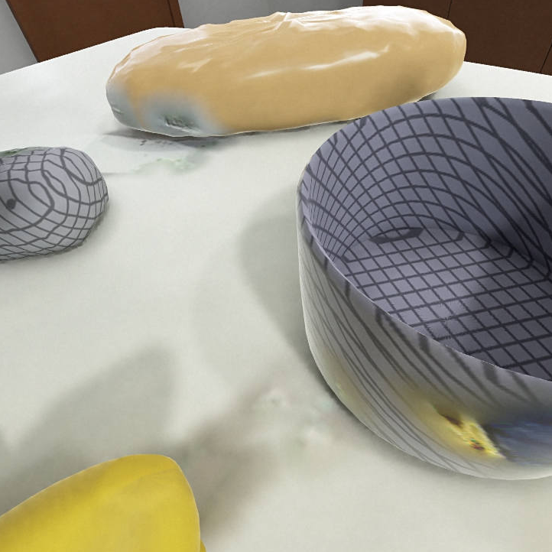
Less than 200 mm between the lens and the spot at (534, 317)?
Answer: Yes.
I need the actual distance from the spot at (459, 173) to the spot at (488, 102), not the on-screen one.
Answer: 27 mm.
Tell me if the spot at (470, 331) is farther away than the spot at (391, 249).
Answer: No.
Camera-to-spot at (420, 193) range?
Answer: 147 mm.
